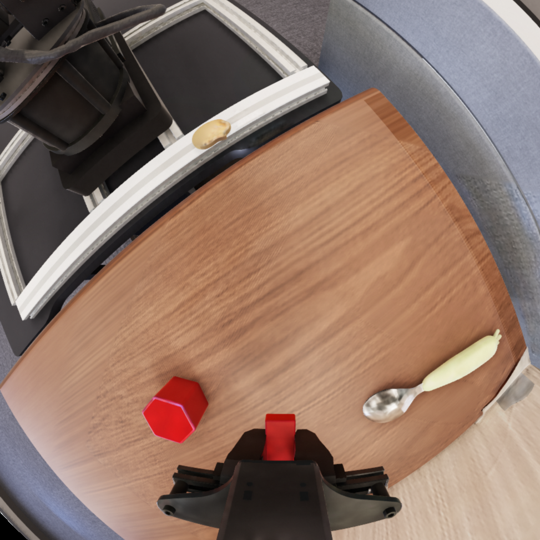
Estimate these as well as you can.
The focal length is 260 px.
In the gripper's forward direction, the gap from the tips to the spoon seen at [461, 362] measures 2 in.
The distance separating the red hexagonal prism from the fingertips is 3 in.
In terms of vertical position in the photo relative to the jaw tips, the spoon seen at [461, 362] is further up.
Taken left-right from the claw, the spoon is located 6 in right.
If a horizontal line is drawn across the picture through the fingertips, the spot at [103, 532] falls below it.
